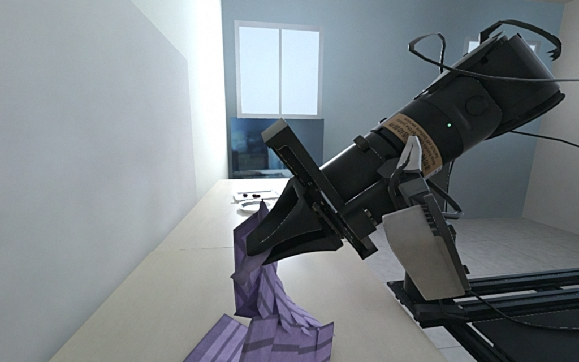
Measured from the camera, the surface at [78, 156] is 19.0 inches away.
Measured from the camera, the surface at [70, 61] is 18.4 inches away.
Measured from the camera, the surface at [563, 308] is 21.1 inches away.
